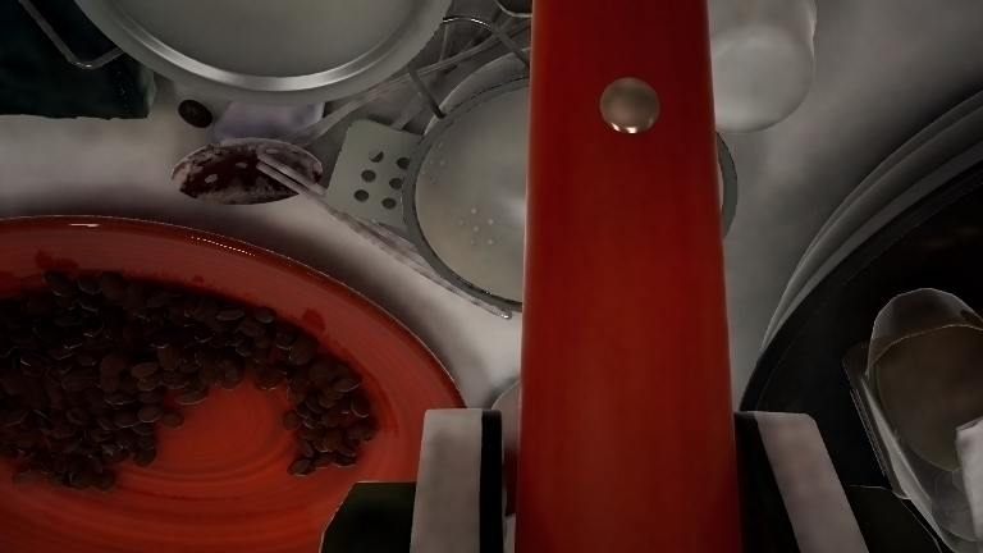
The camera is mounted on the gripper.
Horizontally, the metal utensil at x=314, y=131 is offset from the gripper to the left.
Ignoring sideways offset, the metal utensil at x=314, y=131 is ahead of the fingertips along the approach axis by 23 cm.
